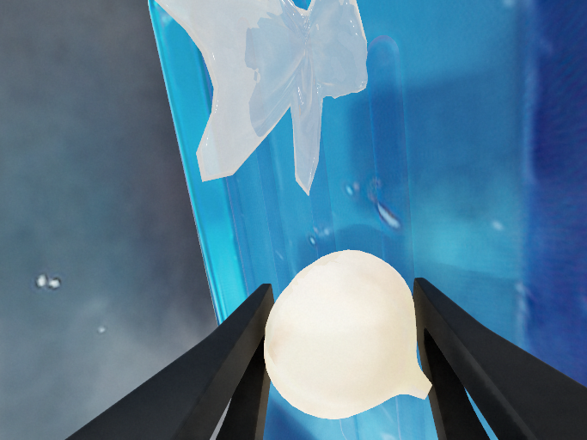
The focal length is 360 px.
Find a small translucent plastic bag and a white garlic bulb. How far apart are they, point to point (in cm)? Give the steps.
Small translucent plastic bag: pixel (299, 70), depth ≈ 15.2 cm
White garlic bulb: pixel (339, 309), depth ≈ 8.9 cm
Gap in the image plane ≈ 8.1 cm
Depth gap = 15.2 - 8.9 = 6.3 cm
Distance = sqrt(gap in the image plane^2 + depth gap^2) = sqrt(8.1^2 + 6.3^2) = 10.3 cm
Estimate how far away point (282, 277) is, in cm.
21.1
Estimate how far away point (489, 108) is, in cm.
10.0
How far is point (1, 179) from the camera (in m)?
0.23
